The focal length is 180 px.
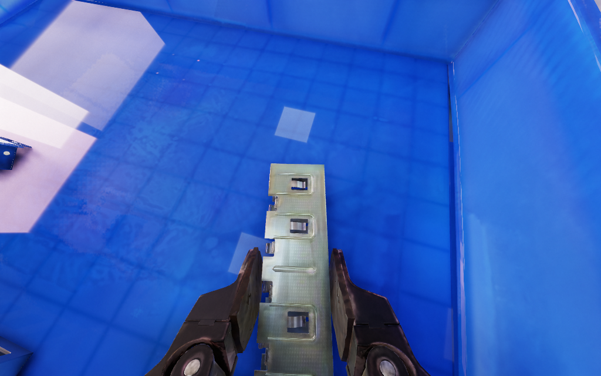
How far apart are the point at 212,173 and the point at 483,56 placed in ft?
0.758

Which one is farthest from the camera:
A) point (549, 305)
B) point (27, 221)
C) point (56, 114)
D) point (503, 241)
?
point (56, 114)

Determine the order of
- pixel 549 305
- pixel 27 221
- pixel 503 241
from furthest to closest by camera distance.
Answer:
pixel 27 221
pixel 503 241
pixel 549 305

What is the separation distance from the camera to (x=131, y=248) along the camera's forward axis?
116 mm

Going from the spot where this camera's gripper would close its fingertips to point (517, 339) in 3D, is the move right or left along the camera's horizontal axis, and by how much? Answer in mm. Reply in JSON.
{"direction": "right", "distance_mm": 96}

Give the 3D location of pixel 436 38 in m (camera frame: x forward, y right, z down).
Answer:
(0.166, 0.128, -0.140)

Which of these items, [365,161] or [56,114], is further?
[56,114]

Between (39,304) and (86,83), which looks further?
(86,83)

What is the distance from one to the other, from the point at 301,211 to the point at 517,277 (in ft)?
0.343

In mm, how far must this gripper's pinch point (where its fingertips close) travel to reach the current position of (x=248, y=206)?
53

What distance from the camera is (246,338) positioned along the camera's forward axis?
0.215 feet

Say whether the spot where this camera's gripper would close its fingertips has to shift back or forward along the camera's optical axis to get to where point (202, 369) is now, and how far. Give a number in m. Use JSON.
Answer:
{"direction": "back", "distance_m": 0.050}

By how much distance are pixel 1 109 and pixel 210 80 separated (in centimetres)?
18.8

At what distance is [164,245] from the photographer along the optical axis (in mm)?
116

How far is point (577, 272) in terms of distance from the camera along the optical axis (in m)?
0.065

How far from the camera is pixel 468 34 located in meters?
0.157

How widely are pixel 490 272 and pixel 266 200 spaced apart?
0.441 feet

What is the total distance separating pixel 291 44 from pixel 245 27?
0.196 ft

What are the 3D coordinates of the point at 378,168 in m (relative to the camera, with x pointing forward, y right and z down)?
(0.136, 0.060, -0.015)

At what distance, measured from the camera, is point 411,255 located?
0.371 feet

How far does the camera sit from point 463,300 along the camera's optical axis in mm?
103

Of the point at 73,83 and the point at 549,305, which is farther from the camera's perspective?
the point at 73,83

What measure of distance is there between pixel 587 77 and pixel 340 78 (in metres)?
0.141

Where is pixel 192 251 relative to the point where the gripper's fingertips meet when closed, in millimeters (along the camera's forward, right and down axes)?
(20, -68, 3)

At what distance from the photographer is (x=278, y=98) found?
0.163m

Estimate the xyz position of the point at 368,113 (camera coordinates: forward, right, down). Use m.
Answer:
(0.156, 0.060, -0.066)

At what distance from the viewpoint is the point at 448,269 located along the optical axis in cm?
11.0
